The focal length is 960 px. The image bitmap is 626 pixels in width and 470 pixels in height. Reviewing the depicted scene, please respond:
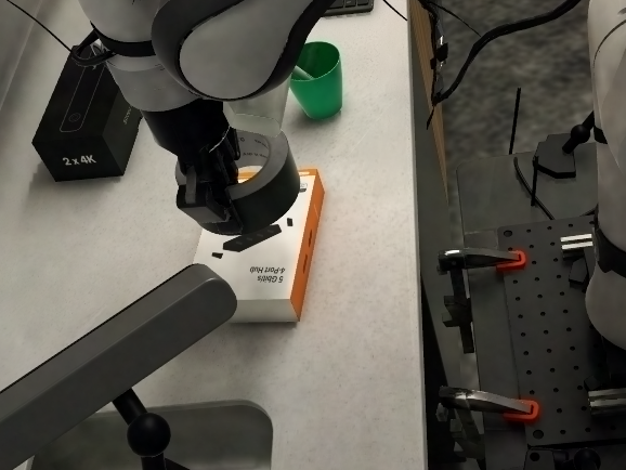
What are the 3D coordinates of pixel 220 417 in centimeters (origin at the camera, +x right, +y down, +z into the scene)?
(-10.0, 19.7, 104.0)

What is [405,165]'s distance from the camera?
1.166 meters

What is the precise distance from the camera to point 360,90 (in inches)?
50.29

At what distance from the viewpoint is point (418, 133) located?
1579mm

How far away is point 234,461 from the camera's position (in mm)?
1109

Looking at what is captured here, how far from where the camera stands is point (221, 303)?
572mm

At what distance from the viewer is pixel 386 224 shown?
3.644 ft

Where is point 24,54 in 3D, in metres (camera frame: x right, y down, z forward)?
(-0.460, -0.287, 1.525)

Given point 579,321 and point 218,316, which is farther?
point 579,321

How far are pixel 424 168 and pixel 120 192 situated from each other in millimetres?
560

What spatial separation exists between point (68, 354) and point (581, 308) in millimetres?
696

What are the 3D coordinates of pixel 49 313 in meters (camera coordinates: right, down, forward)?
(-0.314, 0.093, 1.144)

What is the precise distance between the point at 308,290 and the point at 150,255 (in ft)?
0.716

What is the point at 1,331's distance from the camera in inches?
44.96

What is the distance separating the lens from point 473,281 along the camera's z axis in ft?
3.840

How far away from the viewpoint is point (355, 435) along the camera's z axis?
940mm

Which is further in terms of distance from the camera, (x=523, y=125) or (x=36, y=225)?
(x=523, y=125)

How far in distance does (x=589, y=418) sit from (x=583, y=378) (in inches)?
1.93

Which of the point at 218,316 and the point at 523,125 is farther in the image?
the point at 523,125

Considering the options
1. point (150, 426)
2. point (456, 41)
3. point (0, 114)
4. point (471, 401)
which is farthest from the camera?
point (456, 41)

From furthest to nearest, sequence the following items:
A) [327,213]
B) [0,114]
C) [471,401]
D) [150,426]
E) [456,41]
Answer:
[456,41], [0,114], [327,213], [471,401], [150,426]

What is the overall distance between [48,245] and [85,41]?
1.563ft

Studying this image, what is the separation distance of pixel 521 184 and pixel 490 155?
1.116 m
